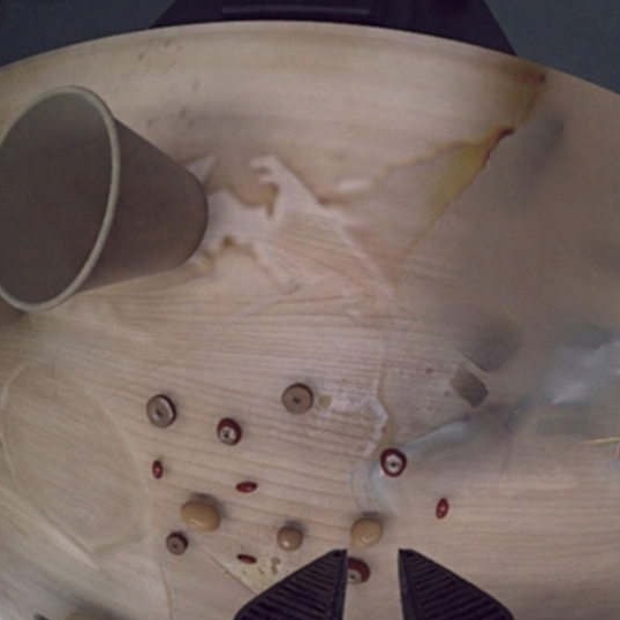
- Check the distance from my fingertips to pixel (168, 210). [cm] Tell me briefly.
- Straight-line range from the fingertips to pixel (168, 210): 14.5 cm.
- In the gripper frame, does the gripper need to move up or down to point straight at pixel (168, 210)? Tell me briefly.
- You'd move up.
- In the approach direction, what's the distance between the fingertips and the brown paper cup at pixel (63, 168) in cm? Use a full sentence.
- Measured along the approach axis, the fingertips are short of the brown paper cup at pixel (63, 168) by 1.3 cm.
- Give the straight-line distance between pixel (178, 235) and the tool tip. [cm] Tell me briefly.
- Pixel (178, 235) is located 14.2 cm from the end effector's fingertips.
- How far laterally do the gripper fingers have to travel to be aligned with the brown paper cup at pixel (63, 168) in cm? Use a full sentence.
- With respect to the gripper tips, the lateral displacement of the brown paper cup at pixel (63, 168) is 12.5 cm to the left.
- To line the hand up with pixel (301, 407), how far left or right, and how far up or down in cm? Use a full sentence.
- The alignment correction needed for pixel (301, 407) in the gripper frame is 3.2 cm to the left and 4.0 cm up.
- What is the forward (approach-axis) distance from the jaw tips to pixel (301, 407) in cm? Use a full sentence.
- The along-axis distance from the fingertips to pixel (301, 407) works out to 5.2 cm.
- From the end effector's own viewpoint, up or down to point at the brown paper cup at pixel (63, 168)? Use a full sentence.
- To line up on the brown paper cup at pixel (63, 168), the camera view shows the gripper should go up.
